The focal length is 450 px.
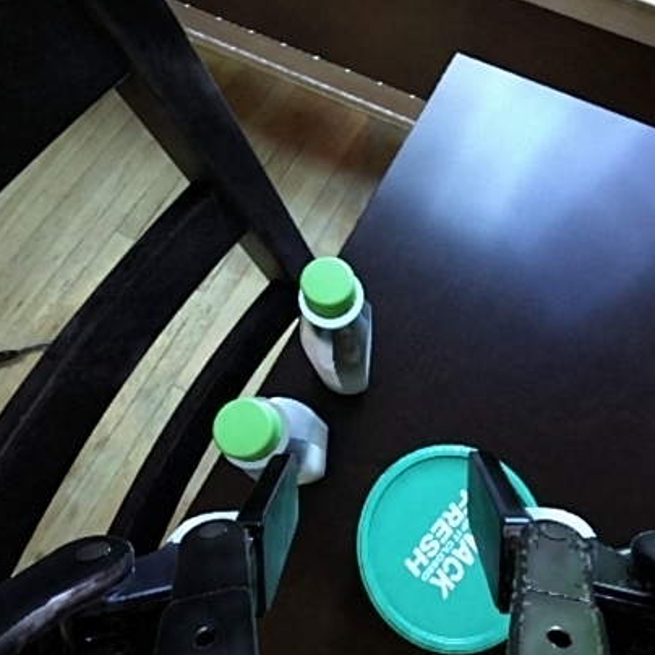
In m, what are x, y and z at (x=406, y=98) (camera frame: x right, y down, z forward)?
(0.241, -0.646, 1.263)

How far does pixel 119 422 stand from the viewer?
114.6 centimetres

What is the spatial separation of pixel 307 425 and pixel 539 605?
0.626 feet

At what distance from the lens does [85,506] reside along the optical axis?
1091mm

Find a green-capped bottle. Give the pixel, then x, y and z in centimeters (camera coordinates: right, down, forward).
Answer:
(328, 333), at (0.4, 0.3, 24.1)

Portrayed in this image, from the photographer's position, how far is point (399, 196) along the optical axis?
404 millimetres

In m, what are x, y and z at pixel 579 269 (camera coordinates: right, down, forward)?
(0.221, -0.049, 0.362)

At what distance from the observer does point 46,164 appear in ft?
4.668

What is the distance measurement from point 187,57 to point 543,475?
34.8 centimetres

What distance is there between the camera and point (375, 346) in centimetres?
36.3

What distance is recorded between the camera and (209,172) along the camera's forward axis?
0.943ft

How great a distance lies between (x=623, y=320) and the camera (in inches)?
13.54

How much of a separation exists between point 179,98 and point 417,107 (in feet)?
3.900

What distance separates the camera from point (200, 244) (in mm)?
314

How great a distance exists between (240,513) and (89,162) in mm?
1545
